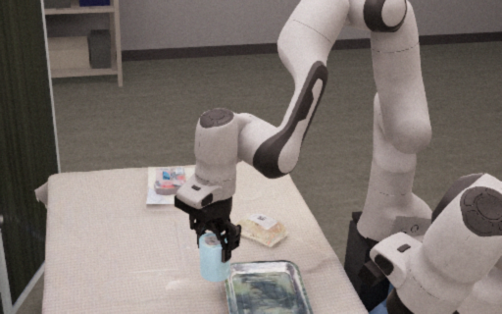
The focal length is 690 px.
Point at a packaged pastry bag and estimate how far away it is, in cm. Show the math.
Location: (261, 225)
Endpoints: (240, 219), (284, 237)
Span in pixels = √((284 - 240)² + (237 - 219)²) = 48 px
Actual span ≈ 12.5 cm
Distance from the camera = focal length · actual span / span in pixels = 690 · 12.5 / 48 = 179.7 cm
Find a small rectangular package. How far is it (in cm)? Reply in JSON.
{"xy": [178, 174], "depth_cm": 199.9}
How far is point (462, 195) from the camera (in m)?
0.82
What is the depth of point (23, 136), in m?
2.46
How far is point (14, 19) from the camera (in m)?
2.29
